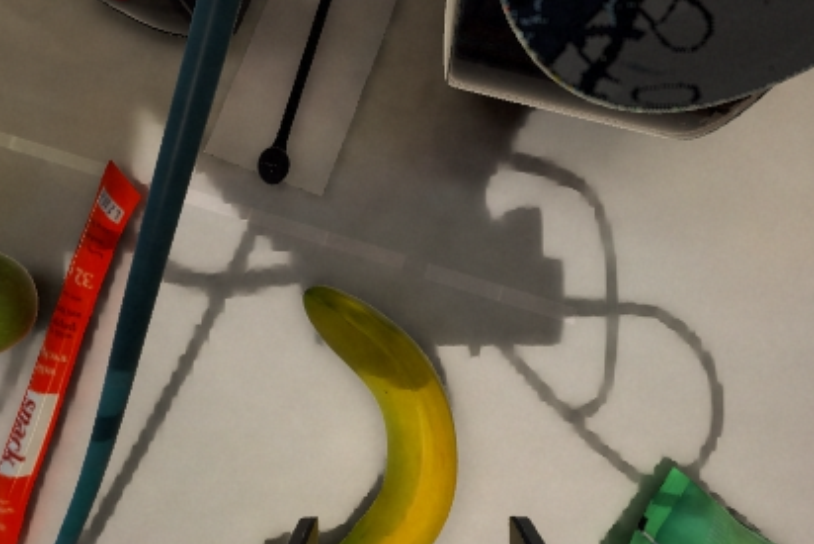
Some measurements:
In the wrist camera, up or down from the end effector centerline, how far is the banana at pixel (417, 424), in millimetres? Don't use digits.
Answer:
Twenty millimetres up.
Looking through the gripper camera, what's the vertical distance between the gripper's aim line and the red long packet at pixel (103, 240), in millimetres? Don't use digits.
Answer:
One hundred twenty-four millimetres up.
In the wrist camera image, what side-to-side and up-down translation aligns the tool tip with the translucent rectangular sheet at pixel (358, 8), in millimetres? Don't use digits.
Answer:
Thirty-four millimetres left, then two hundred eighty-one millimetres up.
